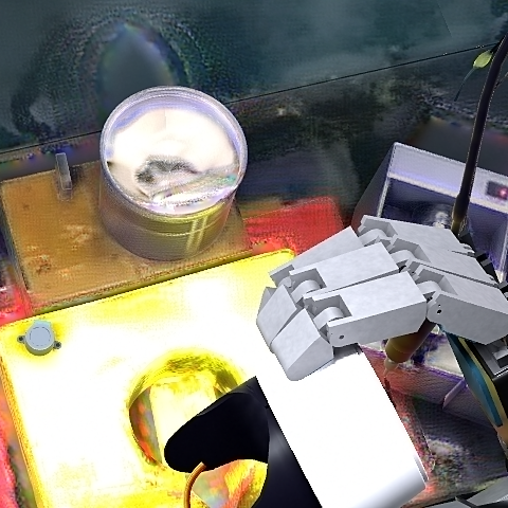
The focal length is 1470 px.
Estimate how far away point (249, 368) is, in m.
1.305
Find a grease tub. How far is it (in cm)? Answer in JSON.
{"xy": [165, 166], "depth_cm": 132.1}
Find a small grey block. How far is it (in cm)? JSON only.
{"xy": [64, 167], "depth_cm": 135.5}
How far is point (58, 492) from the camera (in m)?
1.245
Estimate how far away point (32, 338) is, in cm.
127.9
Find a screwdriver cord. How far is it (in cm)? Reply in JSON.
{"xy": [464, 197], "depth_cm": 101.4}
